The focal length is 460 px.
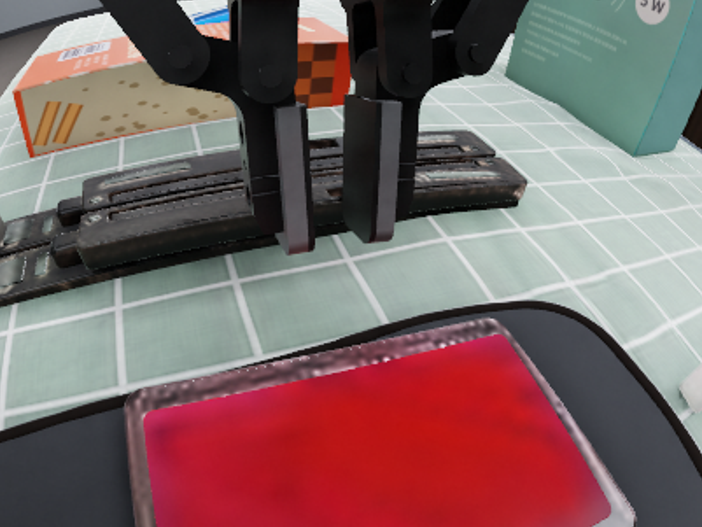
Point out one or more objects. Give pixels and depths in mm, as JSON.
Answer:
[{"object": "teal box", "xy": [625, 58], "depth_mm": 306}, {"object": "red ink pad case", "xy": [300, 482], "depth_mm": 104}, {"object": "black folded laptop stand", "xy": [217, 217], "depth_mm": 173}]

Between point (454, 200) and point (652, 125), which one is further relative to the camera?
point (652, 125)

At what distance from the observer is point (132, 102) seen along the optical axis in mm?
255

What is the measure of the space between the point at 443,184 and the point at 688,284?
0.151 metres

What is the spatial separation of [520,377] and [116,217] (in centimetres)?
16.5

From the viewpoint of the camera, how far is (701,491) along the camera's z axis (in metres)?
0.116

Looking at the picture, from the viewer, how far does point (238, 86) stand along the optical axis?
0.094 metres

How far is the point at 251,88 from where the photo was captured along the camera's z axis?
9.1 cm

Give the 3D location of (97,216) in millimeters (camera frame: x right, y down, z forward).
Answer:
(-104, -22, 171)

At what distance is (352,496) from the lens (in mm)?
102

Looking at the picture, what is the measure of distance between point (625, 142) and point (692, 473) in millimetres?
293

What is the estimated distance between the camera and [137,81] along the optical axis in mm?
249

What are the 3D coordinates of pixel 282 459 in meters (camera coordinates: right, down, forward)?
(-0.017, 0.049, 0.108)

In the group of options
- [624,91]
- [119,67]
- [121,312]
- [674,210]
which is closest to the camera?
[121,312]

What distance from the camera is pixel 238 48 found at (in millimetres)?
89

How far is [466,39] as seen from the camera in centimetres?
10.2

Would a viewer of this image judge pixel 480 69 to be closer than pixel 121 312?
Yes

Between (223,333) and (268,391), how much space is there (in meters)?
0.040
